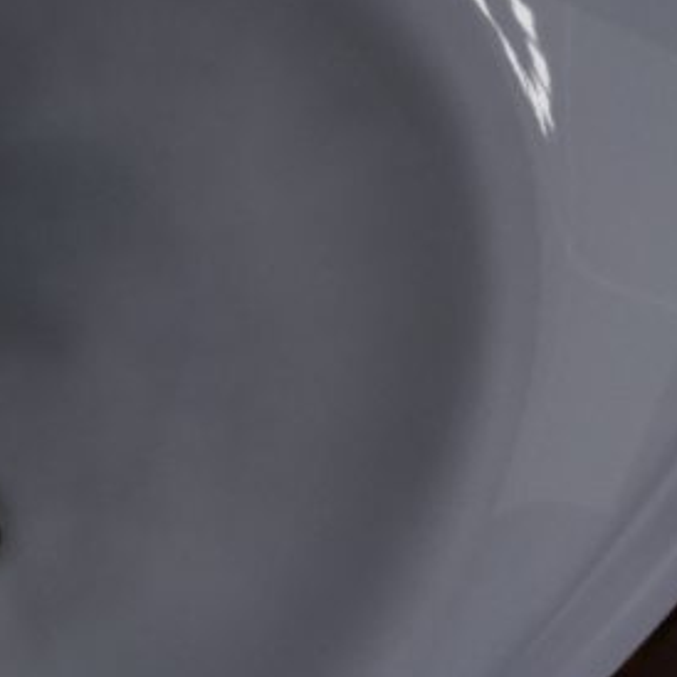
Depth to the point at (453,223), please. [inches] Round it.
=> approx. 8 in
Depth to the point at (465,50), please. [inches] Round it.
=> approx. 7 in
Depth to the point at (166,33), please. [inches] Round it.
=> approx. 8 in
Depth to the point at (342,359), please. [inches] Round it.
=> approx. 10 in
